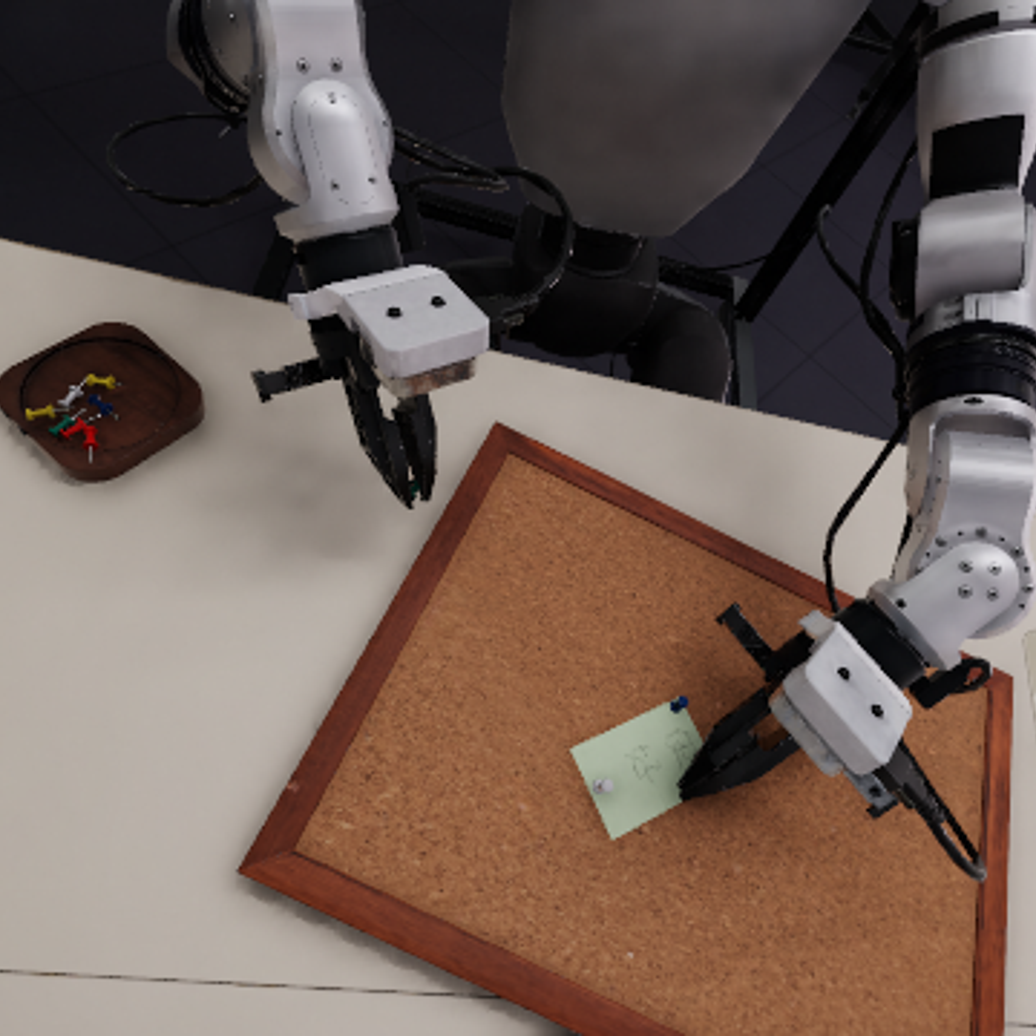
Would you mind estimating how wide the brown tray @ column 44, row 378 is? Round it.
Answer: 9 cm
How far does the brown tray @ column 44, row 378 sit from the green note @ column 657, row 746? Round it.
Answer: 42 cm
